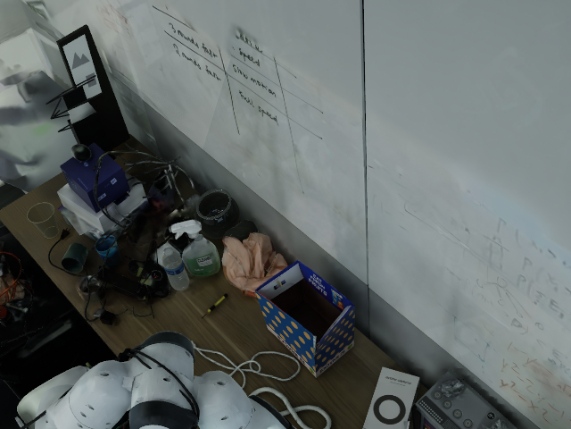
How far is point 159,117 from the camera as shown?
2722 mm

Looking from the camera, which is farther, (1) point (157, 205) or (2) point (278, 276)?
(1) point (157, 205)

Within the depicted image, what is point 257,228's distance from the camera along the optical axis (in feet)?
8.30

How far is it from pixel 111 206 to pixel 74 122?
0.38 m

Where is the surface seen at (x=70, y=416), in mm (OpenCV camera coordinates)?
(-405, 382, 1367)

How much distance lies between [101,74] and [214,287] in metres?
0.92

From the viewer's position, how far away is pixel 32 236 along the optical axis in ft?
8.78

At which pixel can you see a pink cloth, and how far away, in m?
[240, 269], 2.386 m

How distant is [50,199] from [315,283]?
46.70 inches

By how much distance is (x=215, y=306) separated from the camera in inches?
93.84

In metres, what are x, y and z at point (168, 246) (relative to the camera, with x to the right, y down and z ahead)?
(-0.412, 0.111, 2.544)

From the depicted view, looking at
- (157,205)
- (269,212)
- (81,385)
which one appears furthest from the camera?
(157,205)

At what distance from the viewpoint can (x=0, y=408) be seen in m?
2.90

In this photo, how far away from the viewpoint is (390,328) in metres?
2.16

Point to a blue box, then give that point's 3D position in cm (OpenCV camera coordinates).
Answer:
[303, 307], at (5.9, 30.3, 235.2)

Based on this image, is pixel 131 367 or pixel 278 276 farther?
pixel 278 276

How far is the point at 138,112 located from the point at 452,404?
5.567ft

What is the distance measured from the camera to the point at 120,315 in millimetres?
2409

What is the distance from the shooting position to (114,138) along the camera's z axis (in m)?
2.91

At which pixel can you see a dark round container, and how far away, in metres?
[209,213], 2.630 metres
